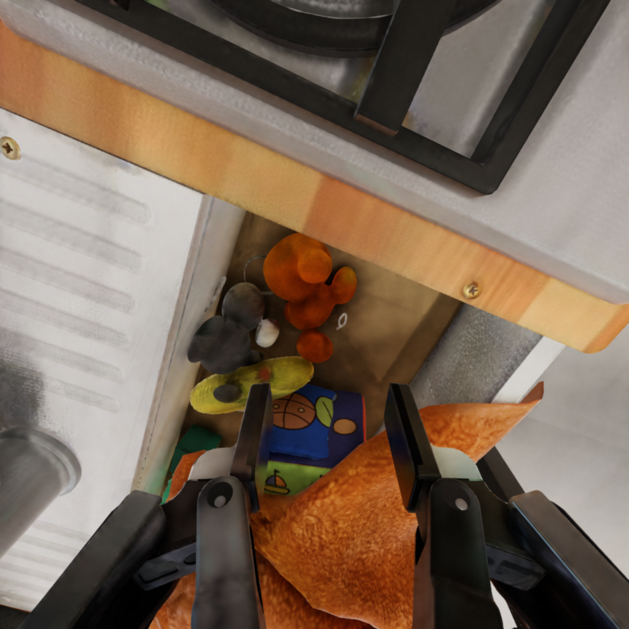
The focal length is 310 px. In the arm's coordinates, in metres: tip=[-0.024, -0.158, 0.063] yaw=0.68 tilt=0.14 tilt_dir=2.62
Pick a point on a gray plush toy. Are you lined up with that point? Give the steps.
Gray plush toy: pixel (222, 354)
Where the gripper would land: (329, 309)
Gap right in the image: about -0.063 m
Gap up in the image: about -0.013 m
Image right, in the arm's axes = (cos(yaw), sin(yaw)) = (cos(0.68), sin(0.68)) = (0.778, 0.629)
Image up, in the arm's axes = (-sin(yaw), cos(yaw)) = (-0.629, 0.778)
Move = gap right * image right + gap up * image up = -0.063 * (0.778, 0.629) + (-0.013) * (-0.629, 0.778) = (-0.041, -0.050) m
New position = tip + move = (-0.024, -0.158) + (-0.041, -0.050) = (-0.065, -0.208) m
Length of the move = sqrt((-0.041)^2 + (-0.050)^2) = 0.065 m
Lined up (within 0.02 m)? 0.065 >= 0.02, so no
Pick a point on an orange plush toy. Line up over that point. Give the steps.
Orange plush toy: pixel (306, 294)
Where the gripper would land: (329, 309)
Gap right in the image: about -0.014 m
Gap up in the image: about 0.021 m
Image right, in the arm's axes = (cos(yaw), sin(yaw)) = (cos(0.68), sin(0.68)) = (0.778, 0.629)
Image up, in the arm's axes = (-sin(yaw), cos(yaw)) = (-0.629, 0.778)
Move = gap right * image right + gap up * image up = -0.014 * (0.778, 0.629) + 0.021 * (-0.629, 0.778) = (-0.024, 0.008) m
New position = tip + move = (-0.024, -0.158) + (-0.024, 0.008) = (-0.048, -0.150) m
Length of the move = sqrt((-0.024)^2 + 0.008^2) = 0.025 m
Already lined up (within 0.02 m)? 0.025 >= 0.02, so no
